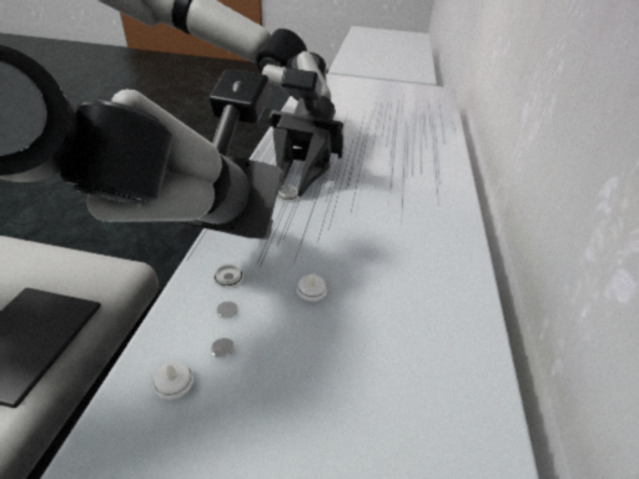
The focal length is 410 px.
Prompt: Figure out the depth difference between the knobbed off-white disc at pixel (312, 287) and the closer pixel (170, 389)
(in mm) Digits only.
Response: 91

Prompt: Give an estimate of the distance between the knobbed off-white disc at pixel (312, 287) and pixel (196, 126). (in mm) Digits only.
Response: 1513

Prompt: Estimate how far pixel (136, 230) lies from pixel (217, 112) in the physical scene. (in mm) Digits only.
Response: 939

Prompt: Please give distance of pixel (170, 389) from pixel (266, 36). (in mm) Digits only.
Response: 524

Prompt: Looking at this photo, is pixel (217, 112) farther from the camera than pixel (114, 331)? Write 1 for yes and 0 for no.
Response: 0

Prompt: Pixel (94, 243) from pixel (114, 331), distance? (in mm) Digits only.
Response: 510

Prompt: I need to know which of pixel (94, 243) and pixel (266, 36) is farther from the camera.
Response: pixel (94, 243)

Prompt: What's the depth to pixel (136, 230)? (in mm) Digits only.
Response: 1185

